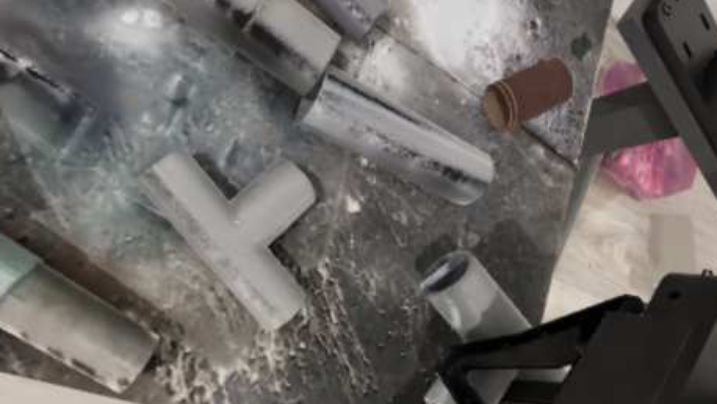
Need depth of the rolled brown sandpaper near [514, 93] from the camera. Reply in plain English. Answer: That's 26.1 centimetres.
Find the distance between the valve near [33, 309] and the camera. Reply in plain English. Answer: Depth: 12.4 centimetres.
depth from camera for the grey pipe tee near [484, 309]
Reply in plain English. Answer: Its depth is about 16.9 centimetres.
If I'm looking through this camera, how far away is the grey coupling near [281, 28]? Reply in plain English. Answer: Its depth is about 17.5 centimetres.
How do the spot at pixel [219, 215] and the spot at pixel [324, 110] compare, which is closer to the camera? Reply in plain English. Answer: The spot at pixel [219, 215] is in front.
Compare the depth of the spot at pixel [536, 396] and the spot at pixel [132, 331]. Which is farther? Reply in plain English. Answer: The spot at pixel [536, 396] is further away.
